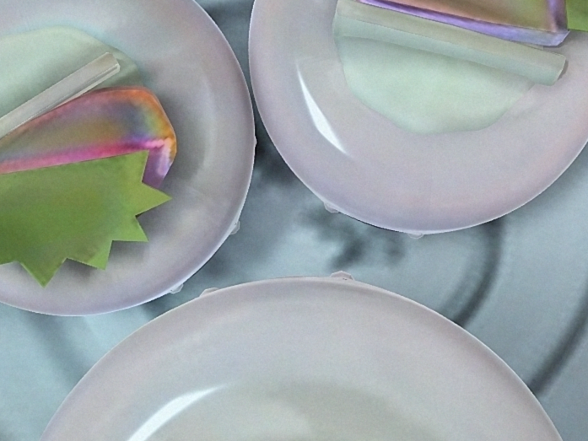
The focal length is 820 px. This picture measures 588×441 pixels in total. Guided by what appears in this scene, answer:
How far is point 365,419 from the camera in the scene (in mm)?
82

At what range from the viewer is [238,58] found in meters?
0.185

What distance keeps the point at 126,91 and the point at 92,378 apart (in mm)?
58

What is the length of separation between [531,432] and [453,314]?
0.307 feet

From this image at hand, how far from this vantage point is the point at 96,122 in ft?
0.439

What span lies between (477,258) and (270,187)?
0.158ft

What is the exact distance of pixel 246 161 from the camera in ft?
0.501

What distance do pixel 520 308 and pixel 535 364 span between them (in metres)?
0.013

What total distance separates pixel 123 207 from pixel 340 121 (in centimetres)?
4.0

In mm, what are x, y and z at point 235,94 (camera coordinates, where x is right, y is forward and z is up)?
(-10, 151, 23)

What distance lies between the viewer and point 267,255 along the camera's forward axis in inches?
7.14

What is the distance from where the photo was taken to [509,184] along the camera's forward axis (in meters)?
0.145

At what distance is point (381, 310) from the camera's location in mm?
88

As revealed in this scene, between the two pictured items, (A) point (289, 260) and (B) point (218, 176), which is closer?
(B) point (218, 176)

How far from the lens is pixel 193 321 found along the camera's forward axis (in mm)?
88

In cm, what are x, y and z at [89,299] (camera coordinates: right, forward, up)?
(-3.6, 14.7, -1.4)

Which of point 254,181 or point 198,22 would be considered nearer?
point 198,22

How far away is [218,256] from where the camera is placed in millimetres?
182

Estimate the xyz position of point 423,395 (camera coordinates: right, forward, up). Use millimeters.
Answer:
(13, 83, -18)

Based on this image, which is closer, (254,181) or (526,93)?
(526,93)

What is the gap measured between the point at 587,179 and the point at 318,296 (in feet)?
0.360
